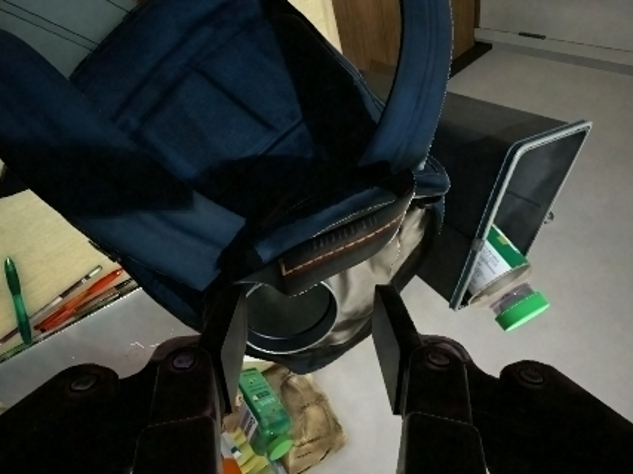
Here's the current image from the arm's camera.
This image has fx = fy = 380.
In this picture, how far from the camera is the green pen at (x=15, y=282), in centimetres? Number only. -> 47.3
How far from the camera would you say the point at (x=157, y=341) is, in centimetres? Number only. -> 65.5
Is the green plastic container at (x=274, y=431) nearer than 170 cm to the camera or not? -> Yes.
